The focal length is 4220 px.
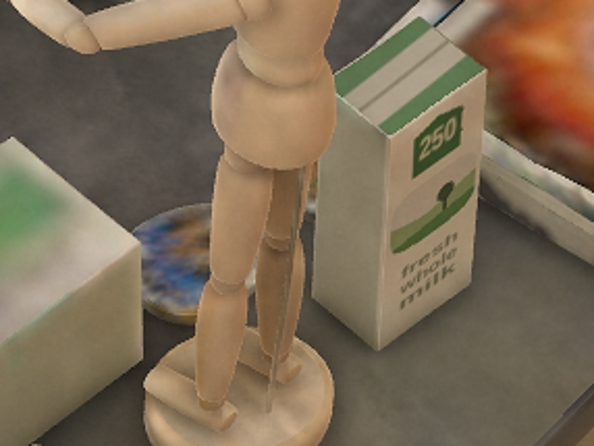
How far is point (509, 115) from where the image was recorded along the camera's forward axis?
167.7 cm

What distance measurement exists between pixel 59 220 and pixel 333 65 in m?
0.196

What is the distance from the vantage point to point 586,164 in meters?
1.660

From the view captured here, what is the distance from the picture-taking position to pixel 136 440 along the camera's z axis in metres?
1.630

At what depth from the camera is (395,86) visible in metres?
1.579

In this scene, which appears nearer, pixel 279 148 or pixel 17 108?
pixel 279 148

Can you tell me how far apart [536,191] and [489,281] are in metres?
0.041

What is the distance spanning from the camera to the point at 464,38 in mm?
1705

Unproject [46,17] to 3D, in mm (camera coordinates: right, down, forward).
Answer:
(-85, -70, 1432)

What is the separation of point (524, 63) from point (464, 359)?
126 mm

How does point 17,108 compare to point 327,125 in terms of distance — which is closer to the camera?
point 327,125

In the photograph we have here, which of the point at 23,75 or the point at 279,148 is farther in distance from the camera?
the point at 23,75

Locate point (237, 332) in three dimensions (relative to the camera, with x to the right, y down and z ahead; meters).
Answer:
(-0.022, 0.041, 1.566)

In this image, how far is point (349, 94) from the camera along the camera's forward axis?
1575 mm

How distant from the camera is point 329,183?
5.299 feet

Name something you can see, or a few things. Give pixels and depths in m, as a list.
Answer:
- white green milk carton (422, 135): 1.578 m
- green white box (19, 326): 1.574 m

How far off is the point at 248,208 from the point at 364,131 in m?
0.084

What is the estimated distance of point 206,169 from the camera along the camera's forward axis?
172.1 centimetres
